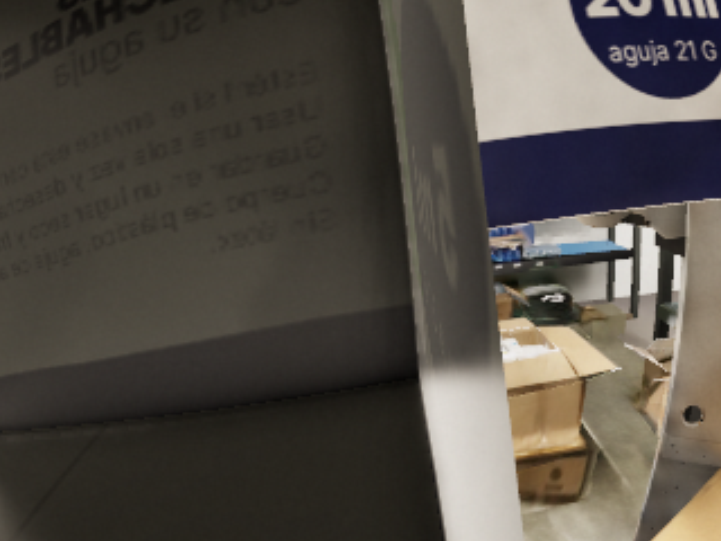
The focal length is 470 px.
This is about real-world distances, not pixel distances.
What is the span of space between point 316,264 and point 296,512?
0.046m

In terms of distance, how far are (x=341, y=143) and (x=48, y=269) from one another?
0.073 metres

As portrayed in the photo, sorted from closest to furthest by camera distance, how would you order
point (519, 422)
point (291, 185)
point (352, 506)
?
point (352, 506) → point (291, 185) → point (519, 422)

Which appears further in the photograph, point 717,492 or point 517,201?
point 717,492

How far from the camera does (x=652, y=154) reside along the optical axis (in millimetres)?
101

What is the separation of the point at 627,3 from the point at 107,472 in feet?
0.536

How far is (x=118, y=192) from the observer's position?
0.087 meters

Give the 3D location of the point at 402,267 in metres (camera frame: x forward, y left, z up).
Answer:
(0.089, -0.008, 0.001)

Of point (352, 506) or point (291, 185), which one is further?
point (291, 185)

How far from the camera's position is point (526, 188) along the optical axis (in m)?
0.109

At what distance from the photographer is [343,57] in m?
0.079

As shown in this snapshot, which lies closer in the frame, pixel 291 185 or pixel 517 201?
pixel 291 185

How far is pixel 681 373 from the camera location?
17.65 inches

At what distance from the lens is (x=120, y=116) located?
8.3 centimetres

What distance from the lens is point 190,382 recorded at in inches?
3.88

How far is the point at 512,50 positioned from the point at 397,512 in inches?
3.99

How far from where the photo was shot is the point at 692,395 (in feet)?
1.452

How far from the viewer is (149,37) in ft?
0.256

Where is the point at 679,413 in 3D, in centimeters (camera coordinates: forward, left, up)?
(45.6, -38.6, -16.4)

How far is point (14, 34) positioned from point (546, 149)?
12.8 centimetres

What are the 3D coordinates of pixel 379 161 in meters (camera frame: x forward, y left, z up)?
(0.084, -0.003, 0.020)

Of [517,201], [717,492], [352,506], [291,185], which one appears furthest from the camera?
[717,492]

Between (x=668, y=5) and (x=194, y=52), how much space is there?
0.114 metres
